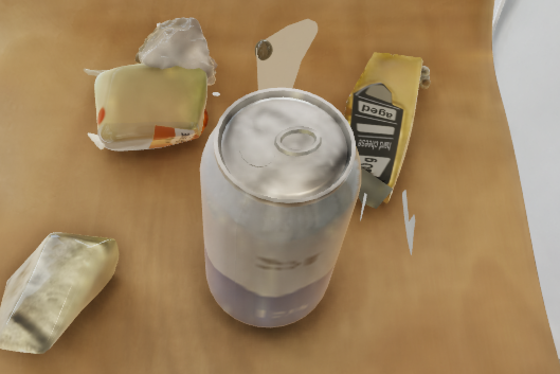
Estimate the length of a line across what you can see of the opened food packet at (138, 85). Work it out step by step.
Real size ~ 6.6 cm
Opposite edges: (94, 88), (215, 80)
Size in pixels = sqrt((215 - 94)**2 + (88 - 80)**2) = 121 px
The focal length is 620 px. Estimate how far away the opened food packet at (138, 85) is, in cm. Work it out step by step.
Distance from the camera = focal length * real size / size in pixels = 620 * 6.6 / 121 = 33.8 cm
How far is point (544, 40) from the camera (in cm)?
77.2
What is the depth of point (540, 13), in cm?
76.4
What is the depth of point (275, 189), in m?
0.228
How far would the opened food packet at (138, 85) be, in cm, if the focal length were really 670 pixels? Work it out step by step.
Distance from the camera = focal length * real size / size in pixels = 670 * 6.6 / 121 = 36.5 cm
